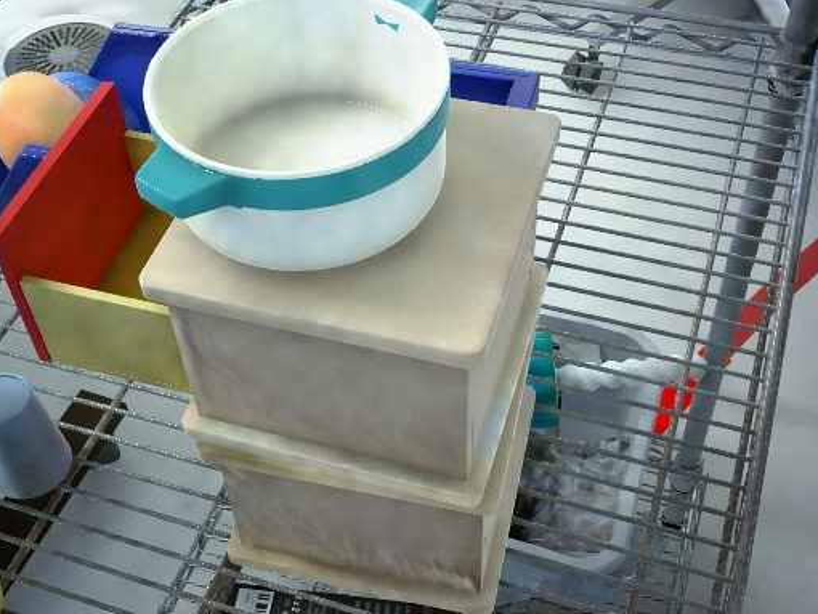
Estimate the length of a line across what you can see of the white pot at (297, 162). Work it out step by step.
Physical size ~ 11.6 cm
Opposite edges: (149, 125), (445, 125)
Size in pixels = 445 - 149 = 296 px
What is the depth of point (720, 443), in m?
1.506
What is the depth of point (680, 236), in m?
1.767
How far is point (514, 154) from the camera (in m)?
0.508
